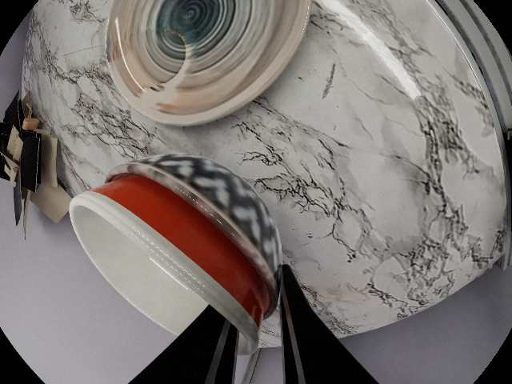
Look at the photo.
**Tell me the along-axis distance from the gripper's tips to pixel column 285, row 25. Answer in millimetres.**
That'd be 87 millimetres.

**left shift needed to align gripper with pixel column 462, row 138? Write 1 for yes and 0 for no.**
0

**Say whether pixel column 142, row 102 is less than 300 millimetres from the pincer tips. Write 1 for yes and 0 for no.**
1

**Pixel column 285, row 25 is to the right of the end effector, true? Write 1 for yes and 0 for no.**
1

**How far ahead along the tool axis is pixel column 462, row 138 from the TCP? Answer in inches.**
Approximately 2.4 inches.

